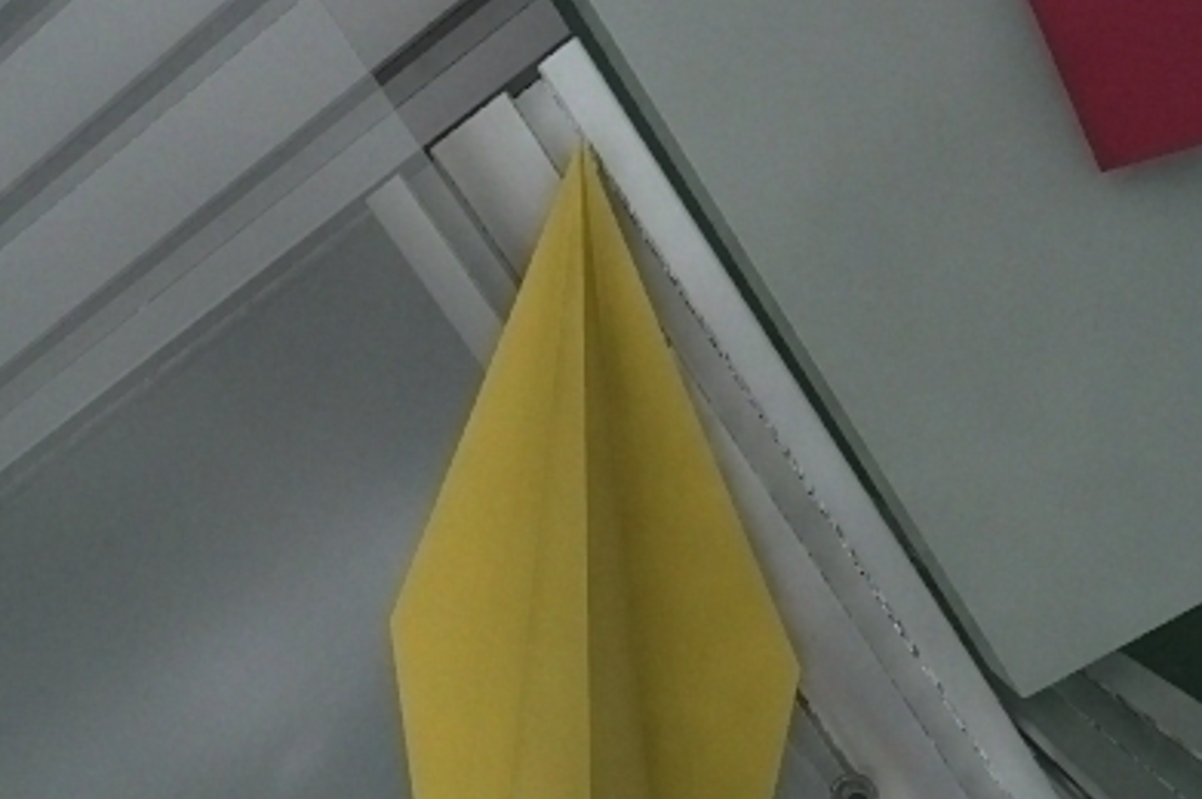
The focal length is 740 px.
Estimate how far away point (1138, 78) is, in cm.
14.2
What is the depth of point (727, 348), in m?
0.17
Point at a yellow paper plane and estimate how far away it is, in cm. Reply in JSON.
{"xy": [585, 554], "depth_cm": 14.8}
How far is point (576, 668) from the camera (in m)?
0.15
